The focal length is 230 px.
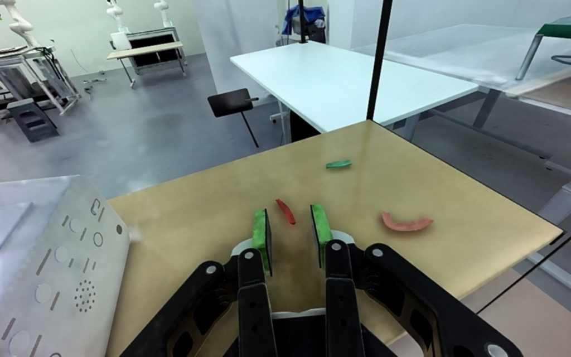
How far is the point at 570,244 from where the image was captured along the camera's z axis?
46.65 inches

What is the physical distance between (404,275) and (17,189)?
0.648 feet

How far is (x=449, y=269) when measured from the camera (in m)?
0.138

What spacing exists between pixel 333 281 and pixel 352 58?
4.355 ft

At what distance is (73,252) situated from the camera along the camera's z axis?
4.57 inches

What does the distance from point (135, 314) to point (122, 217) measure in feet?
0.305

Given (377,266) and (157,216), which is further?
(157,216)

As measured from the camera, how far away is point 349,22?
1.643 meters

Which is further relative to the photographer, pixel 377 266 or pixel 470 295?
pixel 470 295

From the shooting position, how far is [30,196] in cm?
11.7

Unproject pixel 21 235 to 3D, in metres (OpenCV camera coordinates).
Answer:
(-0.116, 0.025, 0.099)

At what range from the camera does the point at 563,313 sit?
0.823 ft

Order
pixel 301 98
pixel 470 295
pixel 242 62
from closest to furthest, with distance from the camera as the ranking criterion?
1. pixel 470 295
2. pixel 301 98
3. pixel 242 62

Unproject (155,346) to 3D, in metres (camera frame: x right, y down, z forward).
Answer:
(-0.047, 0.060, 0.081)

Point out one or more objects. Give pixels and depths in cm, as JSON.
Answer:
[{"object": "pinkish-red scrap", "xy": [426, 221], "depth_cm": 16.2}]

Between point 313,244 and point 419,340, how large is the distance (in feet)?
0.255

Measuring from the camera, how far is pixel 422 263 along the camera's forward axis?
0.142 metres

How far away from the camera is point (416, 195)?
18.6 cm
